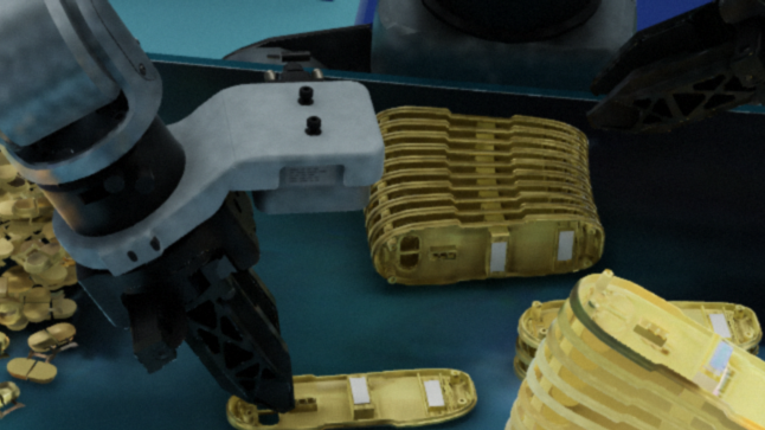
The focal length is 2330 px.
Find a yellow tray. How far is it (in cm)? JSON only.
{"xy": [507, 255], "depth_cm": 97.8}
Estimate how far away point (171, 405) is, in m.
0.922
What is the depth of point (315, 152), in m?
0.813
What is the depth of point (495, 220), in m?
0.978
